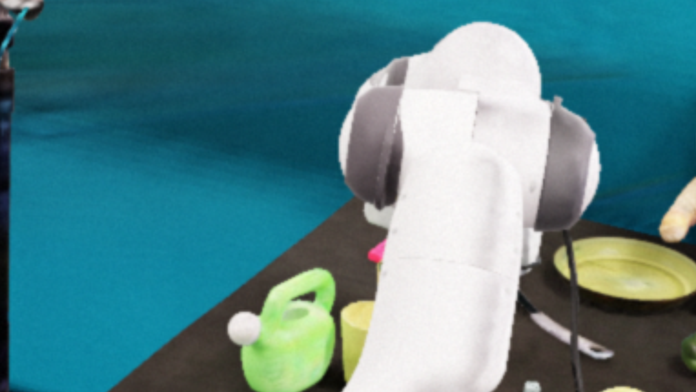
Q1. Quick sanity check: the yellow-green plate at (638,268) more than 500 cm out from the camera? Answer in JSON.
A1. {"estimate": false}

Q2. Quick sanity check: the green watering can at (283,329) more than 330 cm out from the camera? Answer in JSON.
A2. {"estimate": false}

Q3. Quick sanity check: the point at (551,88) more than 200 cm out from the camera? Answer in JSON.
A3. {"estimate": true}

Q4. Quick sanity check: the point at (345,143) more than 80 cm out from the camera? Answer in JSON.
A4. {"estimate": true}

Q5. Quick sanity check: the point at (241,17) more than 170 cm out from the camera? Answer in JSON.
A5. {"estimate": true}

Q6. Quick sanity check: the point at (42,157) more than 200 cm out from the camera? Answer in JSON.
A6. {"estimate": true}

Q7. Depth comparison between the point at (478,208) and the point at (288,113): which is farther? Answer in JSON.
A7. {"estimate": "point at (288,113)"}

